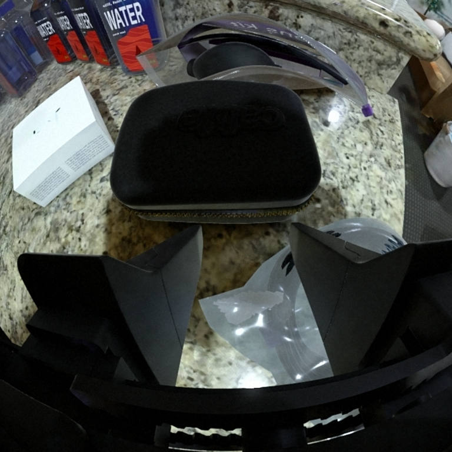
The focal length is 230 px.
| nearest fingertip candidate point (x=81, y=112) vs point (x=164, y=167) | Point (x=164, y=167). |
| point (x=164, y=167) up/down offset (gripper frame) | Up by 3.0 cm. |
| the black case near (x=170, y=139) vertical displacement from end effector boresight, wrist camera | Up by 4.5 cm. |
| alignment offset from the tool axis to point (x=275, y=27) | Right by 3.2 cm, then up by 15.1 cm. |
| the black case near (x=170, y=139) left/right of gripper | Left. |
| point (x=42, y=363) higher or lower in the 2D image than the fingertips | Lower. |
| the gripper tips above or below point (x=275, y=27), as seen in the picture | Below. |
